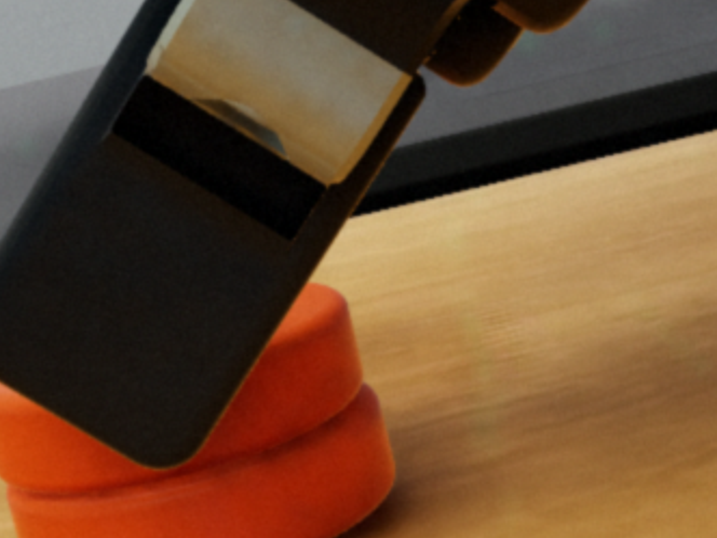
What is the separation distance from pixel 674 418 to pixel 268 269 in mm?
60

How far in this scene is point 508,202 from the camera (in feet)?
1.061

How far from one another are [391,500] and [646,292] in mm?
70

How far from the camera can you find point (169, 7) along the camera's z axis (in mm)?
136

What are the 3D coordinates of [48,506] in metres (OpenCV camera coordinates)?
(-0.028, 0.022, 0.167)

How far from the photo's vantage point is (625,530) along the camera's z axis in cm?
15.8

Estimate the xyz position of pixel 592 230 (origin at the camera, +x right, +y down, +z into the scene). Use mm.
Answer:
(36, -6, 283)

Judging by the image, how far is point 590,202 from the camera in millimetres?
306

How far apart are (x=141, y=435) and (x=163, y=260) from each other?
1.4 cm

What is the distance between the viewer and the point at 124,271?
140 millimetres

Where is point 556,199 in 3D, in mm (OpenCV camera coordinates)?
(34, -12, 315)

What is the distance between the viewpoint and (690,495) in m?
0.162

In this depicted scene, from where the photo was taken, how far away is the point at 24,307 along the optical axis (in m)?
0.141

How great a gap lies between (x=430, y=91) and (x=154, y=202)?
1.351ft

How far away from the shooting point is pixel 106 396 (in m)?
0.142

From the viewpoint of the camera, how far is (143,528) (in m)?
0.162
